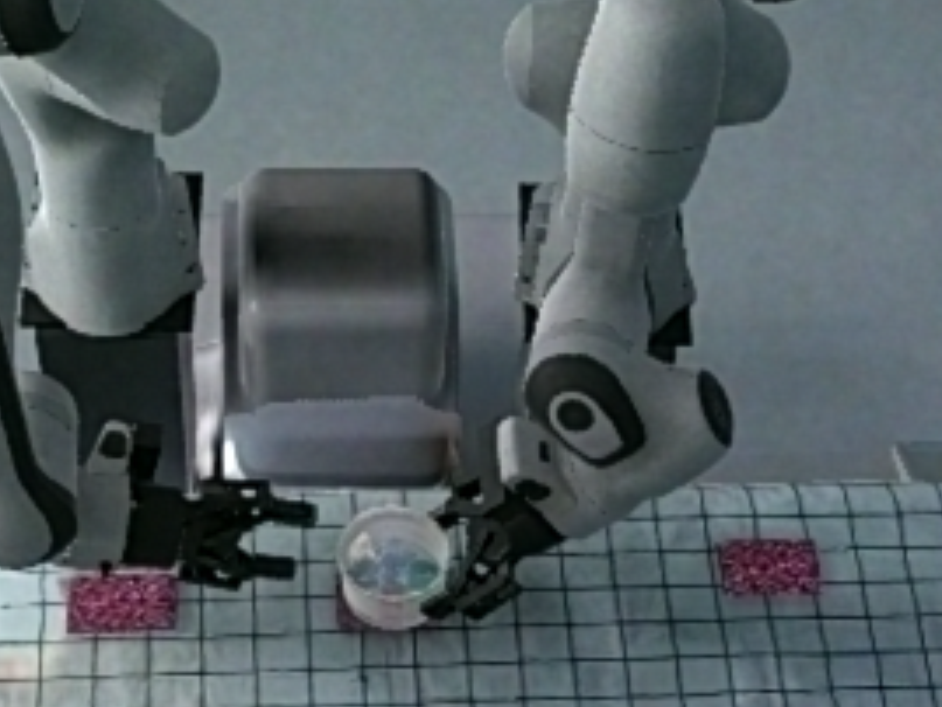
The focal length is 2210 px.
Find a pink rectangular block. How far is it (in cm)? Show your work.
Pixel: (120, 603)
Opposite edges: (66, 603), (177, 603)
Size in pixels = 177 − 66 = 111 px
Real size ≈ 10.0 cm
Distance from the camera = focal length × real size ÷ size in pixels = 2210 × 10.0 ÷ 111 = 199.1 cm
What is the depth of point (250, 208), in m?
2.262
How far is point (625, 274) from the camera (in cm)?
187.2
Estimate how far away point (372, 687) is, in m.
1.992
